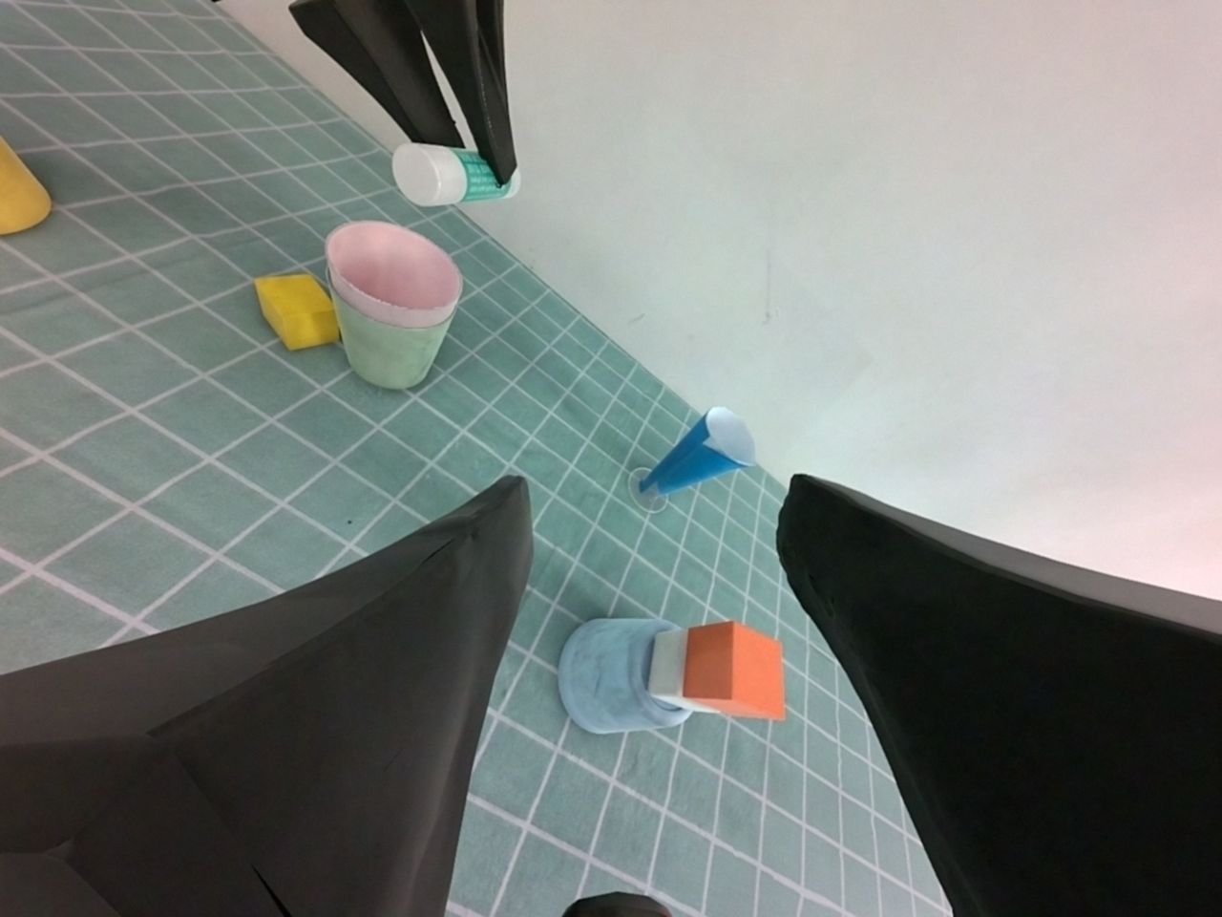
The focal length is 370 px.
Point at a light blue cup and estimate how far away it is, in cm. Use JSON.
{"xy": [606, 692], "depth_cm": 22.6}
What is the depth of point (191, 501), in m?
0.21
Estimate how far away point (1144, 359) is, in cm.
30.8
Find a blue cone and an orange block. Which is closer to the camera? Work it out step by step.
Blue cone: pixel (726, 444), depth ~ 33.7 cm
Orange block: pixel (747, 665), depth ~ 17.9 cm
Compare the depths: 17.9 < 33.7
Answer: orange block
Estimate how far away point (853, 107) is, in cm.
27.9
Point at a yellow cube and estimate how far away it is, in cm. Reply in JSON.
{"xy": [304, 316], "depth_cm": 26.1}
